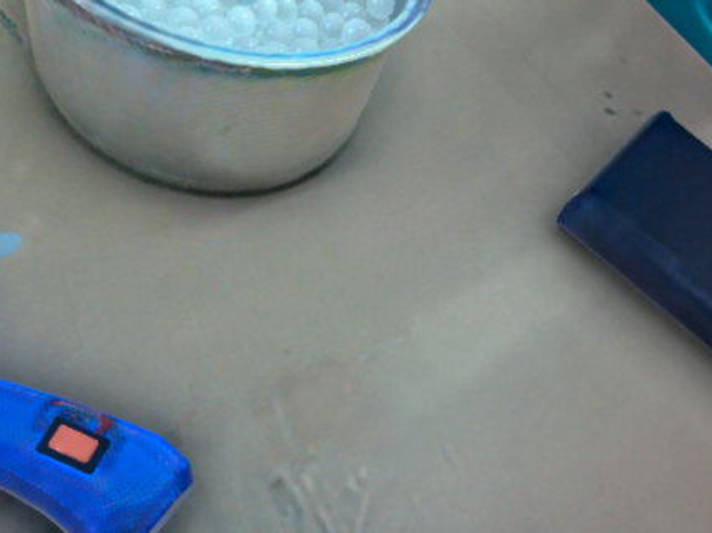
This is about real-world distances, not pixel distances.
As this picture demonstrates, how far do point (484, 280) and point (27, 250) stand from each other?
0.459 ft

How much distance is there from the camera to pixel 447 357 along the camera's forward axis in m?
0.221

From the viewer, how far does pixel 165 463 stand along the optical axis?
160 mm

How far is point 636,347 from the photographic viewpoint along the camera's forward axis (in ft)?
0.801

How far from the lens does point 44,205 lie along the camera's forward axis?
20.9 cm

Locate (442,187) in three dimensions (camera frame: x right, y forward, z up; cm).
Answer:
(3.1, 25.6, 2.8)

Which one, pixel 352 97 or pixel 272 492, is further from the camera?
pixel 352 97

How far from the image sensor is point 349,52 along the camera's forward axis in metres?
0.186

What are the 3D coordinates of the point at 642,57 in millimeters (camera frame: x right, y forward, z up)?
(134, 333, 98)

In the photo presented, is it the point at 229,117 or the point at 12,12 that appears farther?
the point at 12,12

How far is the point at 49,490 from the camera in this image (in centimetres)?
15.3

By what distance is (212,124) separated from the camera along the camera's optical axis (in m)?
0.200

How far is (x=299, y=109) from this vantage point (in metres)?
0.203

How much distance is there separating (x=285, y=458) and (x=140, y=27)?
0.114 meters

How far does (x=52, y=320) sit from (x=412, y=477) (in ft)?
0.348

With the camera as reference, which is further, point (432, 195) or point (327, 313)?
point (432, 195)

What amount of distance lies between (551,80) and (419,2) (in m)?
0.119
